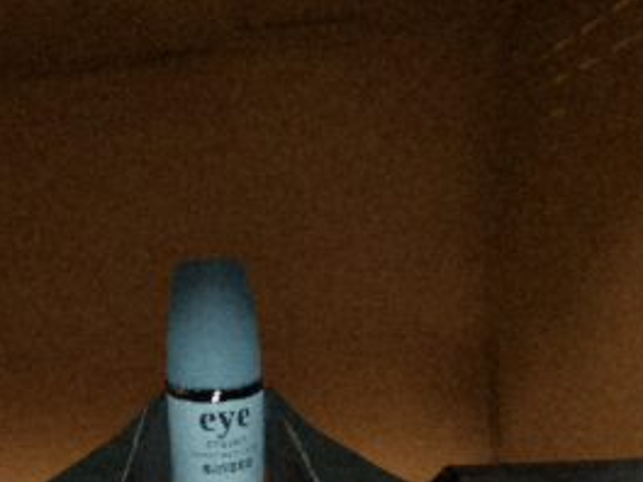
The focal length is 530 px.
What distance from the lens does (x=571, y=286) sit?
0.434 feet

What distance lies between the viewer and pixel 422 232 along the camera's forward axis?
16.5 cm

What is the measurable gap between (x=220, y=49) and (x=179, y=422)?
10.3cm

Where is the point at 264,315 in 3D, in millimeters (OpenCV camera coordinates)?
(-19, 22, 157)

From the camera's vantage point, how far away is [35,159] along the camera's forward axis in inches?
5.64

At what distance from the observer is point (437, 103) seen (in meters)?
0.164

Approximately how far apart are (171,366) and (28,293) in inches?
2.12

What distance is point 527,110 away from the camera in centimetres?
14.9

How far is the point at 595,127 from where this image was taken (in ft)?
0.402

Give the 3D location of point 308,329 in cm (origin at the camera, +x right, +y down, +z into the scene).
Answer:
(-0.6, 2.7, 15.9)

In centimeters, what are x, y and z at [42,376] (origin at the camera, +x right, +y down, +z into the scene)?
(-8.5, 4.1, 14.5)

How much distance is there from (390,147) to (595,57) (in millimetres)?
54

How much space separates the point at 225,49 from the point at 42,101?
5.4cm

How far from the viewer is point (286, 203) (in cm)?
15.7

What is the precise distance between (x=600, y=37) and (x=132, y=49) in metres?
0.110

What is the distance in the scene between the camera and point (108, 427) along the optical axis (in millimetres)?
149

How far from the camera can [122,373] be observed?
0.490 feet
